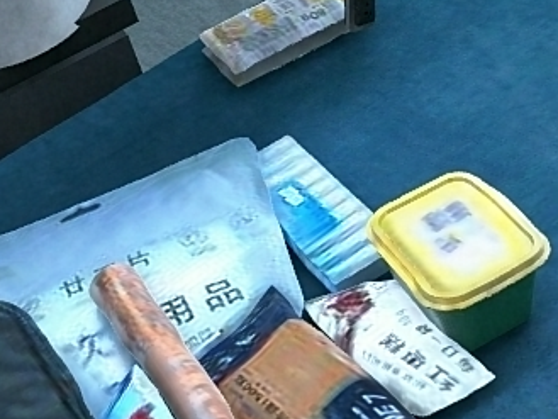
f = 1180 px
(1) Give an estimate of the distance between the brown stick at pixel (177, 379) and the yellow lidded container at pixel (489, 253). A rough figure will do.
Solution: 18 cm.
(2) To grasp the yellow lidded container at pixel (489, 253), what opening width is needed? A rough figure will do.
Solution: 10 cm.
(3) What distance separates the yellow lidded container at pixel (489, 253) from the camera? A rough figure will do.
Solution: 63 cm.
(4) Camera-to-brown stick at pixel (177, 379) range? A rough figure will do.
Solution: 63 cm.
